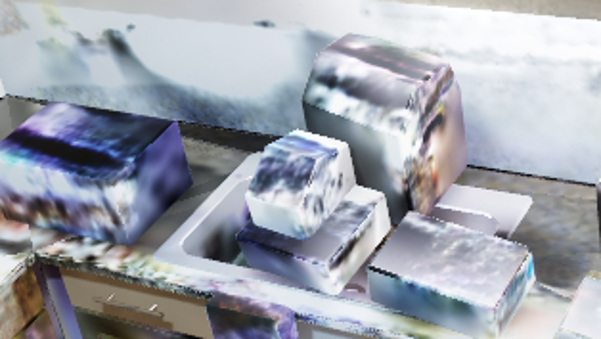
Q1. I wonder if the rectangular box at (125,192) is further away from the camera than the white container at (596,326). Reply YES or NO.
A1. YES

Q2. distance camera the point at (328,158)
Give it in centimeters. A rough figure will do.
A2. about 269 centimeters

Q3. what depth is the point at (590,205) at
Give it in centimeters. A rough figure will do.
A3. about 280 centimeters

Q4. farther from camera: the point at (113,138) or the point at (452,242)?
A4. the point at (113,138)

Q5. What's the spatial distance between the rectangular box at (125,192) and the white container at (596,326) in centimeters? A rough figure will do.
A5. about 114 centimeters

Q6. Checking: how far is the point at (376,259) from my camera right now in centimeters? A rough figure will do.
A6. about 259 centimeters

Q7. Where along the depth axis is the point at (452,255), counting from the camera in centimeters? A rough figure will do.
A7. about 255 centimeters

